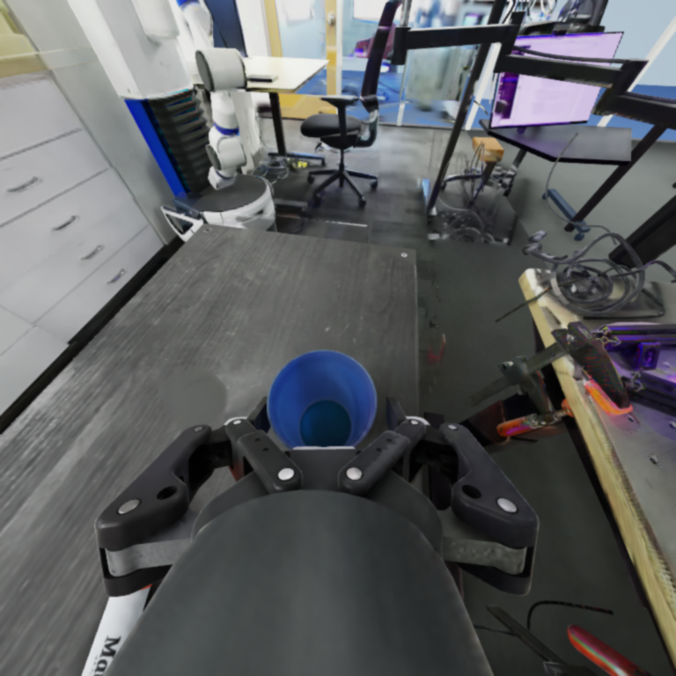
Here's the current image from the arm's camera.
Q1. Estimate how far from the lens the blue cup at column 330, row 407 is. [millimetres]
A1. ~230 millimetres

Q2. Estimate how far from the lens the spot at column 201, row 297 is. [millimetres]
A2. ~315 millimetres

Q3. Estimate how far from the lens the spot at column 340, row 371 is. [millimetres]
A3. ~190 millimetres

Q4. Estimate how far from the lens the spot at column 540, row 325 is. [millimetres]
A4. ~345 millimetres

